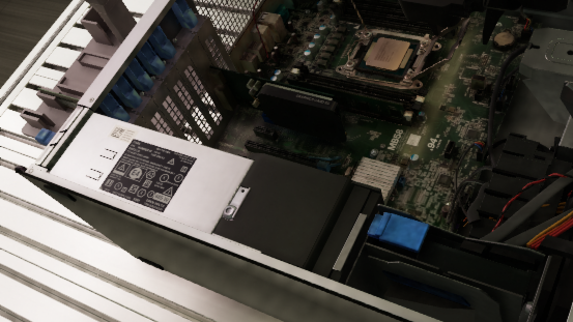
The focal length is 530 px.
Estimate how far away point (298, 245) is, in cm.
34.4
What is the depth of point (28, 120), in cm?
67.8
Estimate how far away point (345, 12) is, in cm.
64.1
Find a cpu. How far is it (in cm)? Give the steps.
Pixel: (379, 51)
Edges: (366, 51), (410, 60)
Apparent size = √((410 − 366)² + (60 − 51)²) = 45 px
True size ≈ 5.1 cm
Distance = focal length × true size / apparent size = 530 × 5.1 / 45 = 60.1 cm
